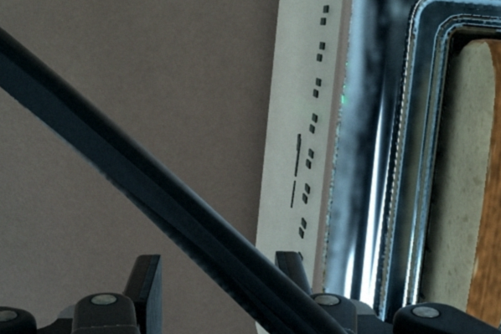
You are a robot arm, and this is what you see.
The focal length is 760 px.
If the end effector wanted to touch the spot at x=461, y=181, how should it shift along each of its own axes? Reply in plain English.
7.6 centimeters right, 1.9 centimeters up and 4.5 centimeters forward to reach the spot at x=461, y=181.
Test item: indicate whether the spot at x=478, y=117 is located left or right of the gripper. Tell me briefly.
Right, I think.
How far forward must the end effector still travel before its fingertips draw level with the spot at x=478, y=117? Answer in a sentence.
The spot at x=478, y=117 is 3.7 centimeters ahead.
